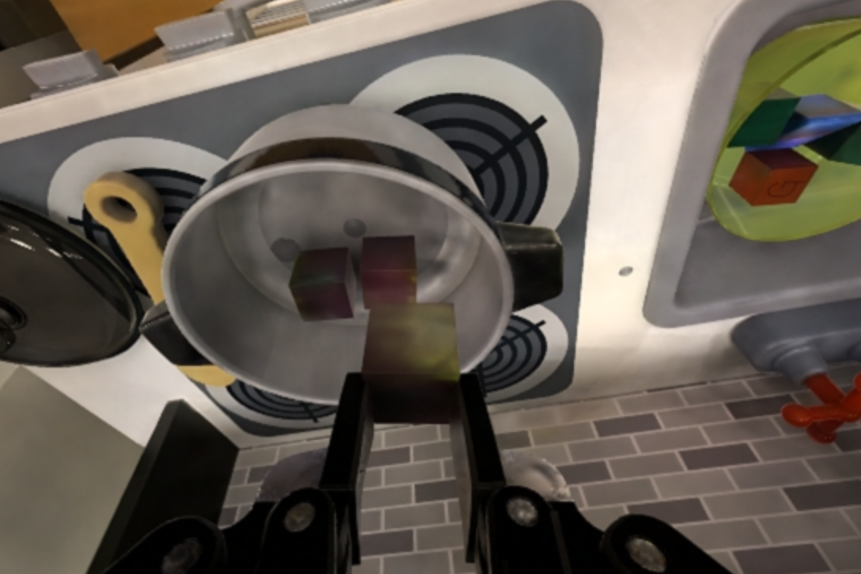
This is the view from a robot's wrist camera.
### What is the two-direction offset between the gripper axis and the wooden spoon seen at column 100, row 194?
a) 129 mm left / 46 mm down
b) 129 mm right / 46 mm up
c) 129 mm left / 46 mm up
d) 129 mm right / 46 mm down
c)

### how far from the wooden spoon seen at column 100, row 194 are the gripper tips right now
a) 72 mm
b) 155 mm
b)

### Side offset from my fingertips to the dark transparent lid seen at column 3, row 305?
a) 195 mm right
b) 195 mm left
b)

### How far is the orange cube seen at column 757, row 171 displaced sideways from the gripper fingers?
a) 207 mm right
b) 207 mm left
a)

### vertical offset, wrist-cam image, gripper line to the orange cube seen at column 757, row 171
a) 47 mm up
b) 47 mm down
a)

